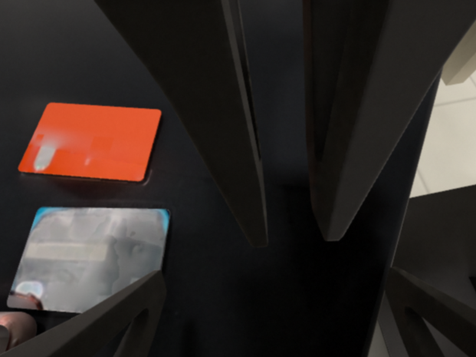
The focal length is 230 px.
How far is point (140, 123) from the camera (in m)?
0.162
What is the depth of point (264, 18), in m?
0.205
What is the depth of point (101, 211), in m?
0.138
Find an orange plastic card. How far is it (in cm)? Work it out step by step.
Position in the image: (131, 141)
Edge pixels: (32, 135), (152, 145)
Size in the image = √((152 - 32)² + (145 - 135)²) = 120 px
Physical size ≈ 8.5 cm
Depth = focal length × physical size / size in the image = 230 × 8.5 / 120 = 16.3 cm
